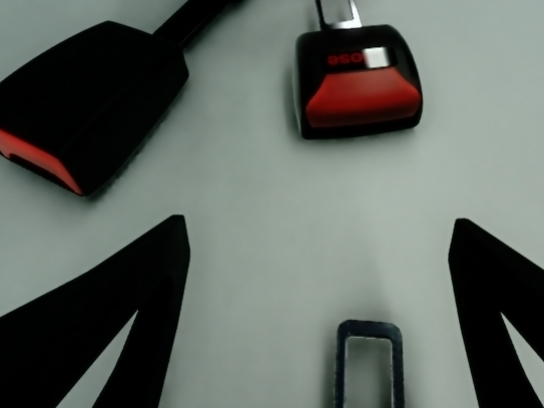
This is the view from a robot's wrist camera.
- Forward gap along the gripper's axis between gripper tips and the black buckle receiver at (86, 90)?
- 0.069 metres
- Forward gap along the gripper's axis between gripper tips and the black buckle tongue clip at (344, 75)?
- 0.077 metres
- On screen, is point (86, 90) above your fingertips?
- yes
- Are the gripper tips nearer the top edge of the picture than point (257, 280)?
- yes
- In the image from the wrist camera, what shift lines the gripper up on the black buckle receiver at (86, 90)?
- 0.088 metres left / 0.008 metres up
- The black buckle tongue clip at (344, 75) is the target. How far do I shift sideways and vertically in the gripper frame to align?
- 0.010 metres right / 0.012 metres up
